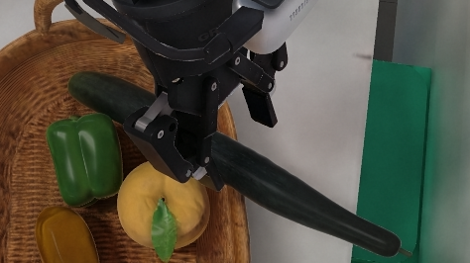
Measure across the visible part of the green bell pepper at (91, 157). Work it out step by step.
Real span ≈ 5.9 cm
Endpoints: (54, 167), (120, 150)
Span in pixels = sqrt((120 - 54)^2 + (167 - 150)^2) = 68 px
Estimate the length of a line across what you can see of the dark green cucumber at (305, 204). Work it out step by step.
Real span ≈ 2.9 cm
Endpoints: (295, 222), (315, 189)
Span in pixels = sqrt((315 - 295)^2 + (222 - 189)^2) = 39 px
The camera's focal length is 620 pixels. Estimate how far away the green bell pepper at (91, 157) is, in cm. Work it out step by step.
Depth = focal length * real span / span in pixels = 620 * 5.9 / 68 = 53.8 cm
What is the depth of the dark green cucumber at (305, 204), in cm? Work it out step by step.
Depth = focal length * real span / span in pixels = 620 * 2.9 / 39 = 46.1 cm
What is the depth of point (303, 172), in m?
0.595
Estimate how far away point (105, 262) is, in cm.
56.4
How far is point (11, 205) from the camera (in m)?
0.589
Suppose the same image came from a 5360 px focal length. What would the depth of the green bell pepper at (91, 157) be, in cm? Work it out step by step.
Depth = focal length * real span / span in pixels = 5360 * 5.9 / 68 = 465.1 cm
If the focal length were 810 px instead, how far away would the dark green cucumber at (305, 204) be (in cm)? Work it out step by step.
Depth = focal length * real span / span in pixels = 810 * 2.9 / 39 = 60.2 cm
